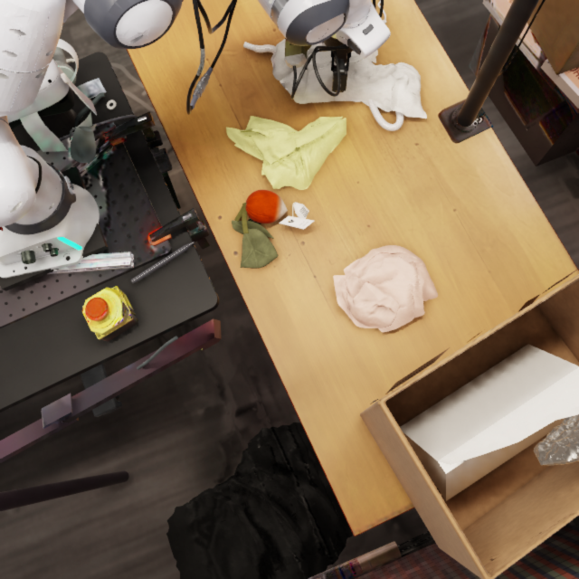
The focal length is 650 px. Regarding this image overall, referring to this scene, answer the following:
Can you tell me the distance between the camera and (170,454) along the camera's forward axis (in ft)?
6.681

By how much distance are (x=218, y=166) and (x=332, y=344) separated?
1.389 ft

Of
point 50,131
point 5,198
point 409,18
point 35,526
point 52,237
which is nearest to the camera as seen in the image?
point 5,198

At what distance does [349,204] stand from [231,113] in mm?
310

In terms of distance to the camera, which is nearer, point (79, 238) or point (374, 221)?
point (79, 238)

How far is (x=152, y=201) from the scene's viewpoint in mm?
1275

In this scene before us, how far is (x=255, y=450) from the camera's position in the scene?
6.610 feet

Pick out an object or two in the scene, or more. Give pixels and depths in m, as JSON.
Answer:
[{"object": "radish plush toy", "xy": [260, 251], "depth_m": 1.260}, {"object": "thick white rope", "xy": [371, 104], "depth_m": 1.316}, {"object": "pale pink cloth", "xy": [391, 281], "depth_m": 1.198}, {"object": "yellow-green cloth", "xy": [282, 169], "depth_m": 1.270}]

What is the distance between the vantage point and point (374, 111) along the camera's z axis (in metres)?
1.312

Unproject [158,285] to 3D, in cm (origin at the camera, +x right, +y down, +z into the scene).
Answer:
(-24.7, -0.8, 123.4)

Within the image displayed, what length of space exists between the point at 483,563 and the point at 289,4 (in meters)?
0.868

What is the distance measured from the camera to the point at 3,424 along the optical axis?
6.800ft

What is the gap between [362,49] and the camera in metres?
1.107

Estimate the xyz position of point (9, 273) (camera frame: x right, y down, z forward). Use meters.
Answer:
(-0.510, -0.029, 1.191)

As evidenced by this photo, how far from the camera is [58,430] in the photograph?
32.72 inches

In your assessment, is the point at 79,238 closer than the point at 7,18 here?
No

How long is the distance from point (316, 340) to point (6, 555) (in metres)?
1.379

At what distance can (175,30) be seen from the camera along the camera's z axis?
1.383 m
